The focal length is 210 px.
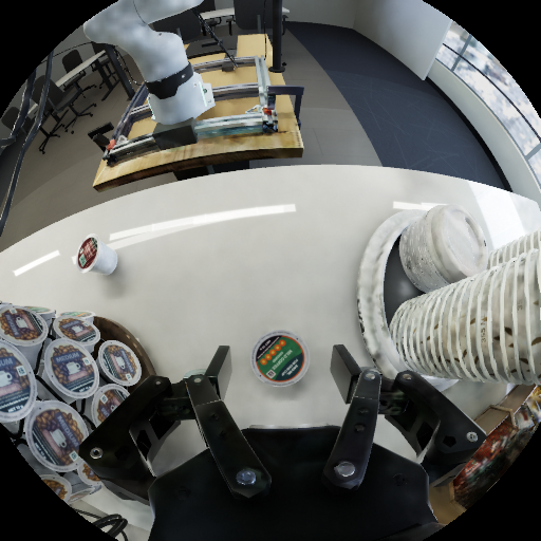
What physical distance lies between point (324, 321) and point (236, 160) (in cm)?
45.3

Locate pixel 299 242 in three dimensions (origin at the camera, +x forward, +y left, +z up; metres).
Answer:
(0.239, -0.033, 0.032)

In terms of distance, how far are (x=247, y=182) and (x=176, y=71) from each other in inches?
14.16

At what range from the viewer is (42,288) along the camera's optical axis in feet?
0.745

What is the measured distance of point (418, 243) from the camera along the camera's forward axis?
0.180 metres

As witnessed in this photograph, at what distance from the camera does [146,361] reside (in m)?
0.192

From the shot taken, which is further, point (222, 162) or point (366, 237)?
point (222, 162)

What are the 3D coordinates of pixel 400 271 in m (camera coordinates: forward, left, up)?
(0.217, -0.152, -0.001)

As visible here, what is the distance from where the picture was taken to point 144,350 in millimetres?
203

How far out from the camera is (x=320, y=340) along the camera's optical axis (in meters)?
0.213

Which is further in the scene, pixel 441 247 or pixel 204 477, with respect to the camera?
pixel 441 247

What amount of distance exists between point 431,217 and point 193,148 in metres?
0.529

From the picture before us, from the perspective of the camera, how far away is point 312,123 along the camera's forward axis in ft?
4.639

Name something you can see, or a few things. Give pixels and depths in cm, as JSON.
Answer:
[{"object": "green lid coffee pod", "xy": [287, 352], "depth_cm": 16.9}, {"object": "cup lid", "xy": [459, 246], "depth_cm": 14.7}, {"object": "round tray", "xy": [374, 284], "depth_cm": 20.3}]

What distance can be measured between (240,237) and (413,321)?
20.3 centimetres

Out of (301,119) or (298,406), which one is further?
(301,119)

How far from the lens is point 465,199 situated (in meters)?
0.261

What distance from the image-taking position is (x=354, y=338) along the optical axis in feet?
0.697
